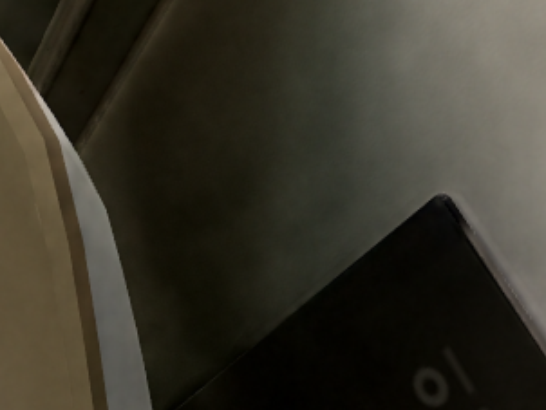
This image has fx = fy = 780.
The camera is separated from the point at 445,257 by 0.29 m.
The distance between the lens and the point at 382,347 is 0.32 m.
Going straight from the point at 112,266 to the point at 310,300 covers 0.28 m.
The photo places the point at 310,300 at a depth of 0.34 m.
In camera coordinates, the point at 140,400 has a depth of 0.07 m.
